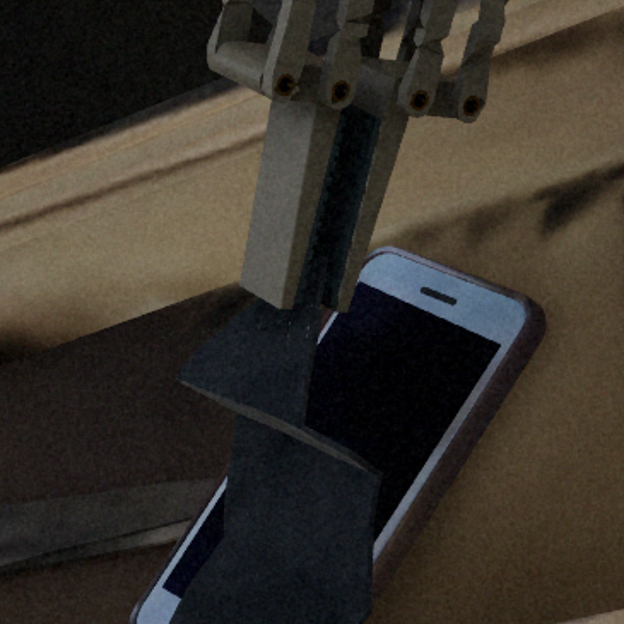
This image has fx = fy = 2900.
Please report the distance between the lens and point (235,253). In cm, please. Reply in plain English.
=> I'd say 105.6 cm.
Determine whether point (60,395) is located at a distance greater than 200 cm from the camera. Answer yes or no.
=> no
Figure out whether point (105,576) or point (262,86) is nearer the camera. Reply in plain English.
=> Point (262,86) is closer.
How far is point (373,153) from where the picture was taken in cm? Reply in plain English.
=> I'd say 78.6 cm.
